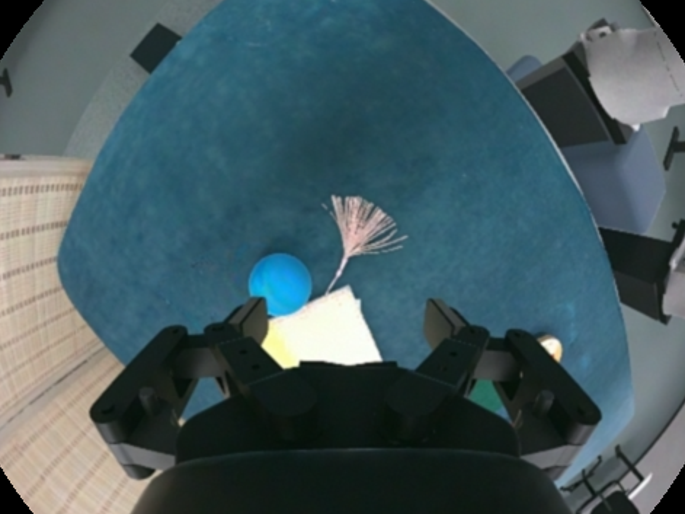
How much distance separates the camera from the blue ball at (284,278)?
A. 173 millimetres
B. 244 millimetres
Answer: B. 244 millimetres
Tell me which of the spot at pixel (370,383) and the spot at pixel (613,134) sits nearer to the lens.
A. the spot at pixel (370,383)
B. the spot at pixel (613,134)
Answer: A. the spot at pixel (370,383)
Quick one: depth of the spot at pixel (153,35)?
A. 790 millimetres
B. 376 millimetres
Answer: A. 790 millimetres
